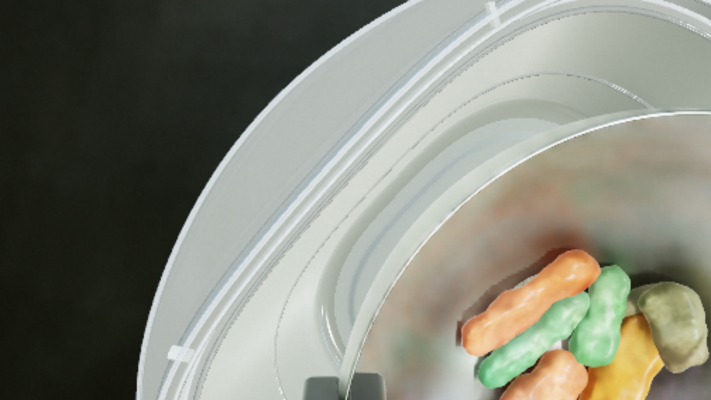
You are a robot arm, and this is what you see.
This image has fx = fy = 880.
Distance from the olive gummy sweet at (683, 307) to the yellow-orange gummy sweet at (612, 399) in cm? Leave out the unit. 2.8
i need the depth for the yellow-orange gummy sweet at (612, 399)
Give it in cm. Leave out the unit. 21.6
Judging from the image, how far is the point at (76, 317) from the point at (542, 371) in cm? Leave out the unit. 13.0
